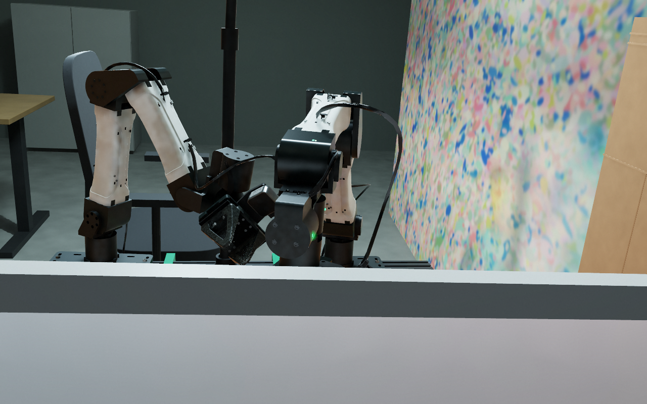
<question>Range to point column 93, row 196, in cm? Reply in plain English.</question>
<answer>The z-distance from the camera to point column 93, row 196 is 115 centimetres.</answer>
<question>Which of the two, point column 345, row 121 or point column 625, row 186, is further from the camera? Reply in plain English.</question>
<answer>Between point column 345, row 121 and point column 625, row 186, the more distant from the lens is point column 625, row 186.</answer>
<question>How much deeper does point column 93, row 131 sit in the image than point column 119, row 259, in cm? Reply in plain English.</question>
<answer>Relative to point column 119, row 259, point column 93, row 131 is further back by 77 centimetres.</answer>
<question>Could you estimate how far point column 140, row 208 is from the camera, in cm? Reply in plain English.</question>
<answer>The z-distance from the camera to point column 140, row 208 is 243 centimetres.</answer>
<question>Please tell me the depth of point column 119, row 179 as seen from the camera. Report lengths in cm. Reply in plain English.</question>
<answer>The depth of point column 119, row 179 is 115 centimetres.</answer>
